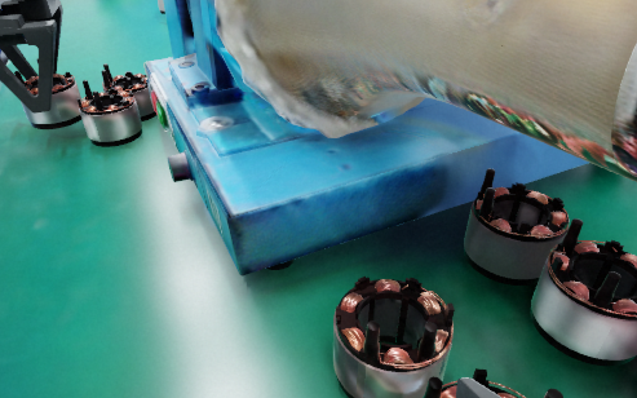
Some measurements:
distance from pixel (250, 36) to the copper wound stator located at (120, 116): 0.215 metres
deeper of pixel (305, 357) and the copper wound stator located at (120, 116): The copper wound stator located at (120, 116)
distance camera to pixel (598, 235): 0.290 metres
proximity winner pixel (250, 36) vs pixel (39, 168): Pixel (250, 36)
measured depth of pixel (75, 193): 0.336 metres
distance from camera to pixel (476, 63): 0.159 metres
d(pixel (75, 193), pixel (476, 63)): 0.302 metres
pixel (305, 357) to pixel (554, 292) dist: 0.118 metres
